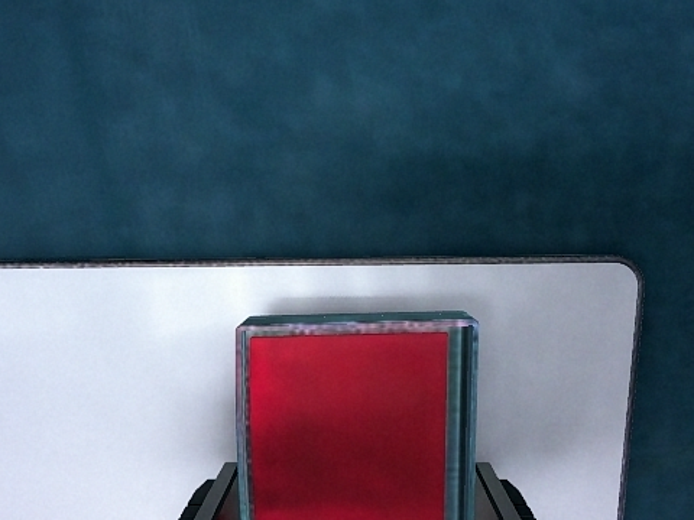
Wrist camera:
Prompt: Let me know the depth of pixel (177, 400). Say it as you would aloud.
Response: fourteen centimetres

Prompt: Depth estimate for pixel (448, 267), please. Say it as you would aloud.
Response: thirteen centimetres

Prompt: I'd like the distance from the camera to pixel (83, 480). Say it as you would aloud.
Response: fourteen centimetres

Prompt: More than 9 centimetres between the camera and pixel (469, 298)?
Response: yes

